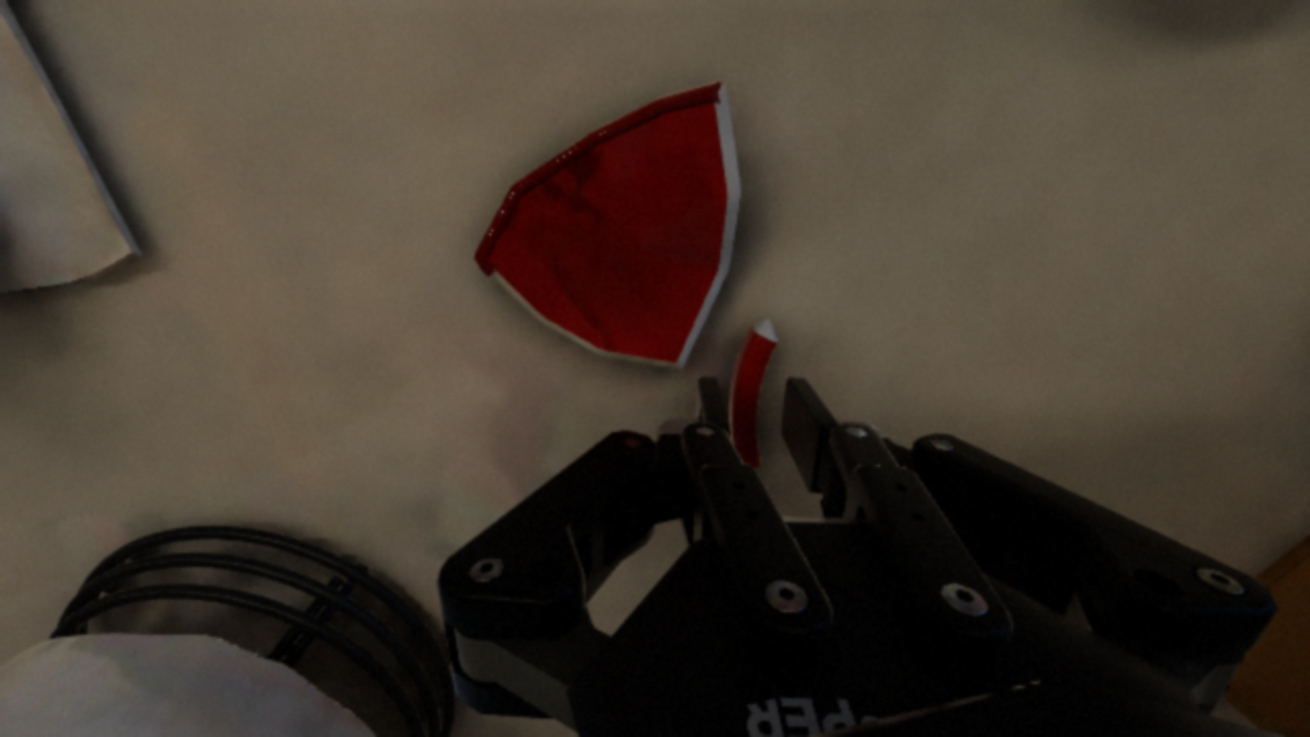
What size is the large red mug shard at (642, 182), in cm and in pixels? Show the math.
Actual size ~ 8.3 cm
Opposite edges: (566, 335), (690, 88)
Size in the image = sqrt((690 - 566)**2 + (335 - 88)**2) = 276 px
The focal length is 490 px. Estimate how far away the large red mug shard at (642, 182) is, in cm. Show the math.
Depth = focal length * actual size / size in the image = 490 * 8.3 / 276 = 14.7 cm
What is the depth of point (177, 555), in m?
0.189
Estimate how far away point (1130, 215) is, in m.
0.161
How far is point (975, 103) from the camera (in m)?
0.150
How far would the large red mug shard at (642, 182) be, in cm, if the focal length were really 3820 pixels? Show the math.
Depth = focal length * actual size / size in the image = 3820 * 8.3 / 276 = 114.9 cm
